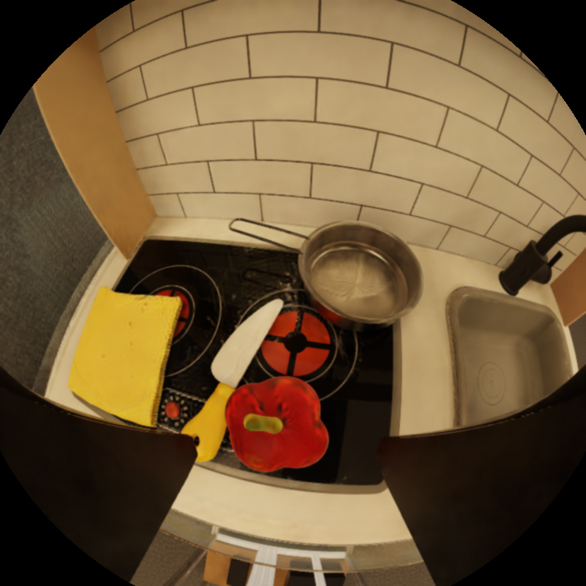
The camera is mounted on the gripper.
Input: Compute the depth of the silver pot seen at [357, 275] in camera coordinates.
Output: approximately 19.3 centimetres
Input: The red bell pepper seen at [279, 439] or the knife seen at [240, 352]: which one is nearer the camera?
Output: the red bell pepper
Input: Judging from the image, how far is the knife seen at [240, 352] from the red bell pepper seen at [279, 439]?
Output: approximately 7.9 centimetres
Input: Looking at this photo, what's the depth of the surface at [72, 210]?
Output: approximately 23.5 centimetres
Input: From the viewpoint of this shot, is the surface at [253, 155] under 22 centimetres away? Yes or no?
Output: yes
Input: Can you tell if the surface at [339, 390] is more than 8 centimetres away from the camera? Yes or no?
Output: yes
